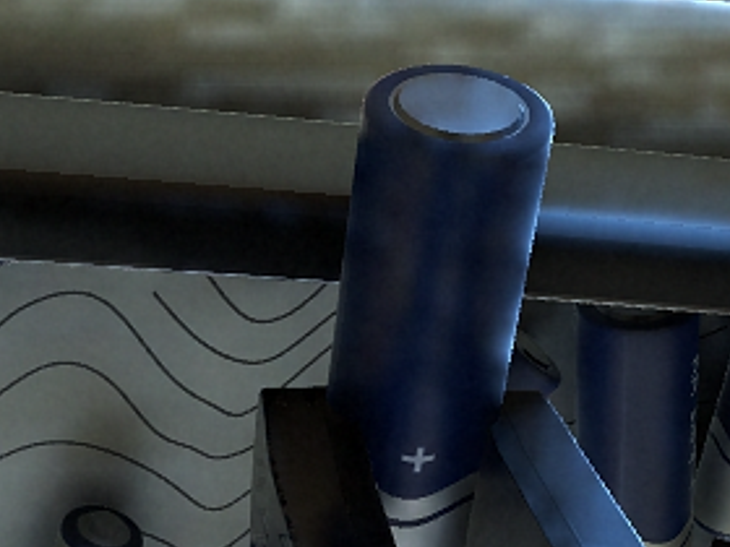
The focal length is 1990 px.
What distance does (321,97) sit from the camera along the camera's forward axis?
0.23 metres

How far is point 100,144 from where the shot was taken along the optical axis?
203 millimetres

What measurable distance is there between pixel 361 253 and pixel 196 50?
8.0 centimetres

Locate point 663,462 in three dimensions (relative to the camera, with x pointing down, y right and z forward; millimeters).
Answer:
(22, 35, 241)

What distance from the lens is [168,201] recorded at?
17.2 cm

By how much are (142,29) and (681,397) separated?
7.6cm

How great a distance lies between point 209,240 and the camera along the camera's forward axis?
17.3 cm

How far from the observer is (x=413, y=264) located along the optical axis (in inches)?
5.84

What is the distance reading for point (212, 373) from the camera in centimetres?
23.6

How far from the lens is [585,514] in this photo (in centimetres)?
14.7

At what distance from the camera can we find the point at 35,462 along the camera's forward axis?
0.24 metres

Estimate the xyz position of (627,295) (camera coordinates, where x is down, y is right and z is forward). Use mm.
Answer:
(2, 24, 187)

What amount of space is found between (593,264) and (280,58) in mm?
59
